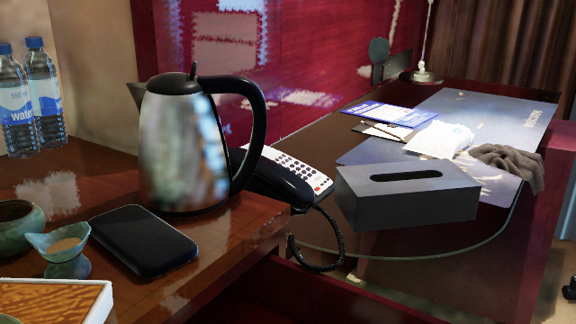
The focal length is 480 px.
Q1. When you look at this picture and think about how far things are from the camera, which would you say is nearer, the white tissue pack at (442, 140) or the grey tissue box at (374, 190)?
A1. the grey tissue box

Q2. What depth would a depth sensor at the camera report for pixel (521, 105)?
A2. 164.3 cm

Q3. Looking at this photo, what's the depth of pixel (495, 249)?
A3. 171.6 cm

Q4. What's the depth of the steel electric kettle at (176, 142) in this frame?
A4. 71.2 cm

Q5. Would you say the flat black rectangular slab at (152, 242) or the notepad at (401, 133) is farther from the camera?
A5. the notepad

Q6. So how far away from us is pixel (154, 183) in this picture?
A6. 73.7 cm

